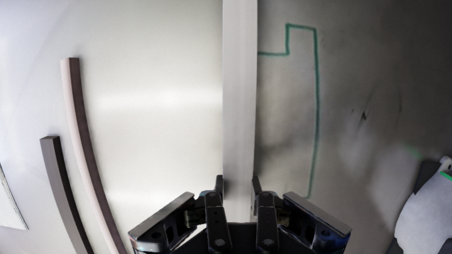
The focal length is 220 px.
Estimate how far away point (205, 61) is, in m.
0.18
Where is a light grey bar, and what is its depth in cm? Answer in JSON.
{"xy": [240, 198], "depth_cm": 19.9}
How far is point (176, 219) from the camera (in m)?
0.15
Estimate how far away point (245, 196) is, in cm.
19.8
